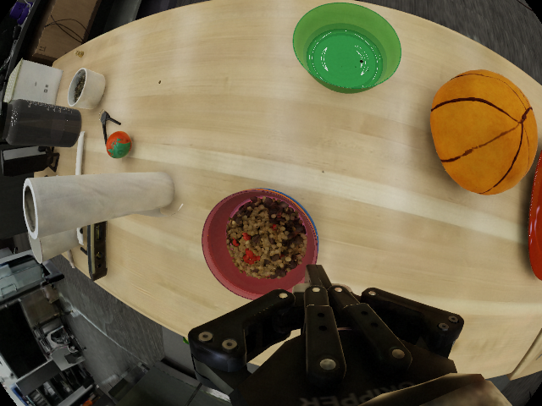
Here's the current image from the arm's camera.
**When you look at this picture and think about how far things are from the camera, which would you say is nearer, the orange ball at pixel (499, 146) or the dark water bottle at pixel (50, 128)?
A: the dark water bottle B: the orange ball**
B

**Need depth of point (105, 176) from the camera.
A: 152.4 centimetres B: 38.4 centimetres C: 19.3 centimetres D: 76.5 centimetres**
C

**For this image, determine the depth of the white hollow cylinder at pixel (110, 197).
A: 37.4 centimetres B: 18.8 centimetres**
B

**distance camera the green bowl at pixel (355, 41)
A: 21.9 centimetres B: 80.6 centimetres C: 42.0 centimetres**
A

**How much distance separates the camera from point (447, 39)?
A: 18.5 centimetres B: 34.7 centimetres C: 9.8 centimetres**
A

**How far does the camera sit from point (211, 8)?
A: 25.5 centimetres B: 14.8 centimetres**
A

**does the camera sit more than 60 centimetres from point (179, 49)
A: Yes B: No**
B

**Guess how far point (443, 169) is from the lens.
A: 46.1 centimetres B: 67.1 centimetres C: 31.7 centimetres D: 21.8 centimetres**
D

